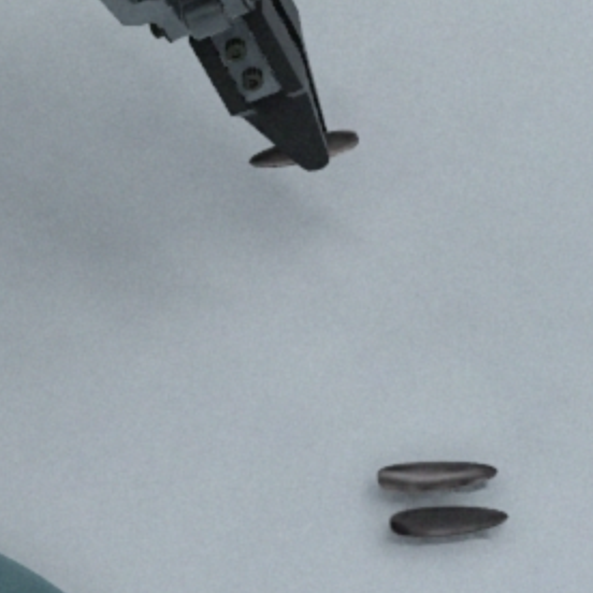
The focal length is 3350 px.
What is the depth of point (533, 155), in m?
0.928
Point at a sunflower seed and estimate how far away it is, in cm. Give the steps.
Position in the image: (456, 473)
Edges: (378, 478), (492, 478)
Size in the image = 492 − 378 = 114 px
Physical size ≈ 2.8 cm
Depth = focal length × physical size ÷ size in the image = 3350 × 2.8 ÷ 114 = 82.3 cm
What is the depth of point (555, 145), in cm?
93.3
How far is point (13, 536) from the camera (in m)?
0.803
